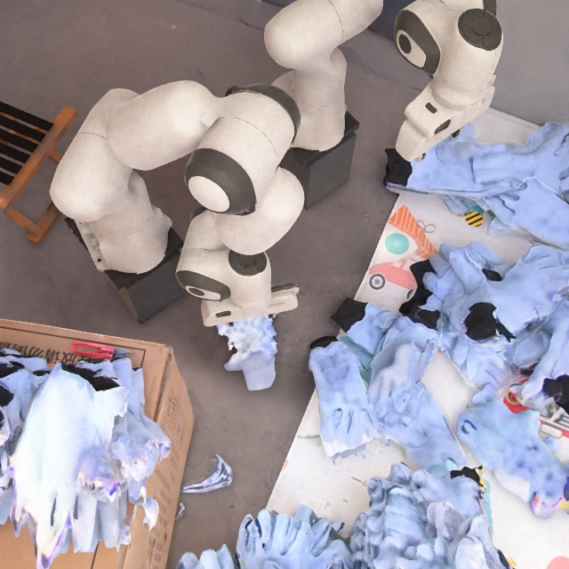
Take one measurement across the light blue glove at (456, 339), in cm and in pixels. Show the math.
True size ~ 11.7 cm
Edges: (440, 325), (481, 360)
Size in the image = sqrt((481 - 440)**2 + (360 - 325)**2) = 54 px
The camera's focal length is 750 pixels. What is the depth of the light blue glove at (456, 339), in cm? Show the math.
Depth = focal length * true size / size in the image = 750 * 11.7 / 54 = 162.5 cm
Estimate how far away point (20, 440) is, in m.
0.98
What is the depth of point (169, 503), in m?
1.48
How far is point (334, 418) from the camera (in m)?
1.56
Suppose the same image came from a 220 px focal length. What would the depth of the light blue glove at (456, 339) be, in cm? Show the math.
Depth = focal length * true size / size in the image = 220 * 11.7 / 54 = 47.7 cm
